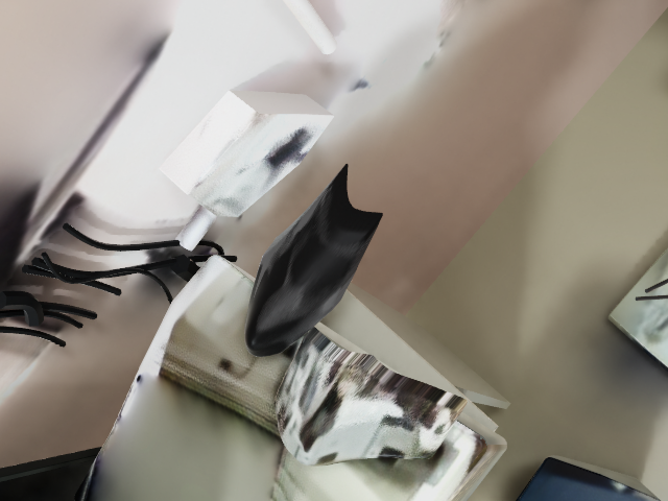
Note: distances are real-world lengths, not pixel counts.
the spot at x=299, y=357 ↔ the spot at x=283, y=297 distance:
7 centimetres
depth reading for the spot at x=271, y=456:
66 centimetres
lens-to-spot at x=216, y=482 distance:
68 centimetres
the spot at x=175, y=456 depth (from camera):
70 centimetres
the spot at x=361, y=434 z-depth:
62 centimetres
